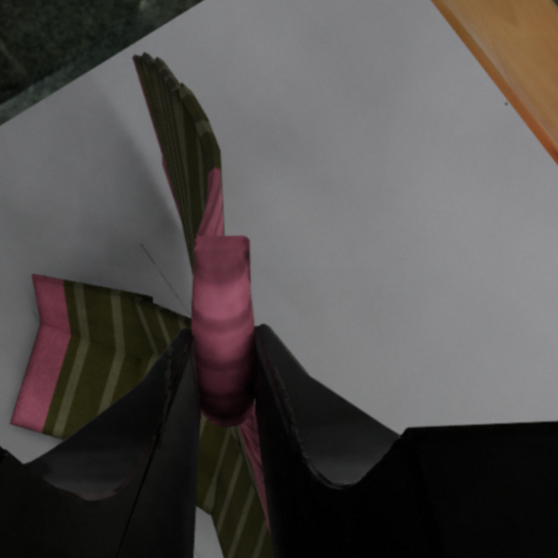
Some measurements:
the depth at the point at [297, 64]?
56.1cm
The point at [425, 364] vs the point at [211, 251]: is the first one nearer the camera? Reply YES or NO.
NO
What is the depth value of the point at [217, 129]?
54.4cm
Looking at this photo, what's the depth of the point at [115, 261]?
51.5cm
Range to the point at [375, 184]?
54.7cm
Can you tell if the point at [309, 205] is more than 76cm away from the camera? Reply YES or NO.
NO
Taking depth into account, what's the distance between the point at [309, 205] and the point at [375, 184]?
5.3cm
